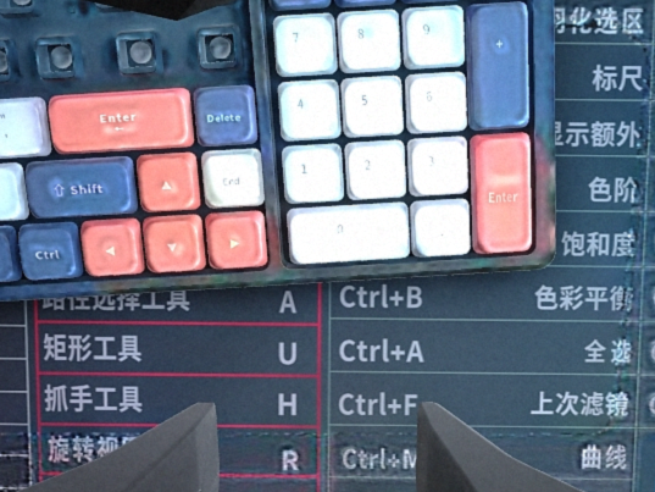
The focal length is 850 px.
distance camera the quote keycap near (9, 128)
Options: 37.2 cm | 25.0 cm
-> 25.0 cm
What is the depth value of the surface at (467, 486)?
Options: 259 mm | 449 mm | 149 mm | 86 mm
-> 86 mm
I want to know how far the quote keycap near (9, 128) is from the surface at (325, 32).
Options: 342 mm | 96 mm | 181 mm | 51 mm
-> 96 mm
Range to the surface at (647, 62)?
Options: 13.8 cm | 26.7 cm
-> 26.7 cm
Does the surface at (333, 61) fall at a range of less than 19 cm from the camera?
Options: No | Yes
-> No
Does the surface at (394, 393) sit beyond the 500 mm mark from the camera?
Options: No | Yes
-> No
